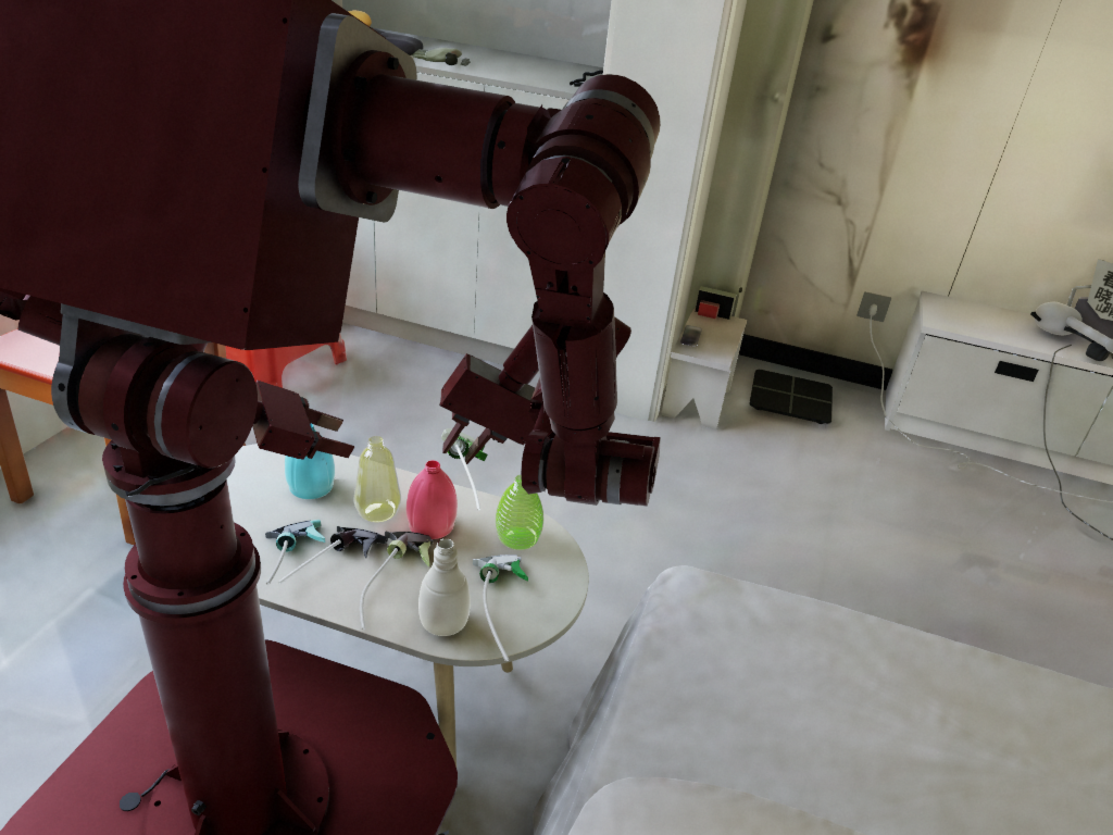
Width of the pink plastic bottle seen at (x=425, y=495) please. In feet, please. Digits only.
0.3
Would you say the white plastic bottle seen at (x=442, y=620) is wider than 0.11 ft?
yes
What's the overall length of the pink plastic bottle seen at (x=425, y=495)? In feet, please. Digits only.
0.5
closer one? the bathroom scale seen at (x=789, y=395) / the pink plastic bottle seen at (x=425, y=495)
pink plastic bottle
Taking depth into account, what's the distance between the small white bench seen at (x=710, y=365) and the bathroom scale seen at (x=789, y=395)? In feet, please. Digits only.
1.5
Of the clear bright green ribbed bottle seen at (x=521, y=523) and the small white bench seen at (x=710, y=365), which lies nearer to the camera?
clear bright green ribbed bottle
